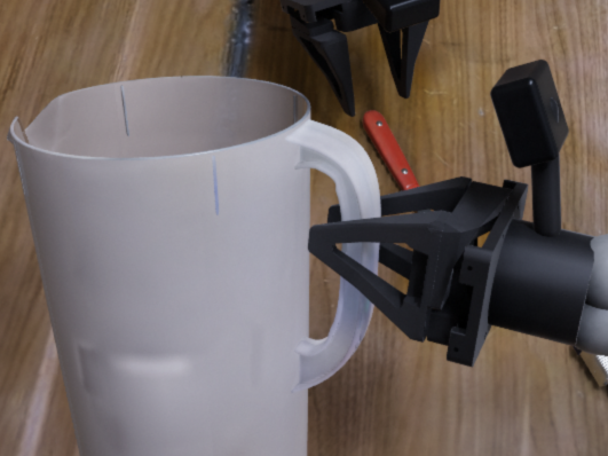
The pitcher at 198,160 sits 54.8 cm from the camera.
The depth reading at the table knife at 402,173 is 90.1 cm.
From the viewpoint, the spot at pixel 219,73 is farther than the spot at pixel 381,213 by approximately 35.8 cm.
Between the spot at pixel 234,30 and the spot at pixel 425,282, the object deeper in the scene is the spot at pixel 234,30.
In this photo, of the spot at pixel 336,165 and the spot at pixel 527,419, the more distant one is the spot at pixel 527,419.
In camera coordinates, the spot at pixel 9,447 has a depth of 77.7 cm.
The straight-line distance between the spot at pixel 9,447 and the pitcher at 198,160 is 33.1 cm.
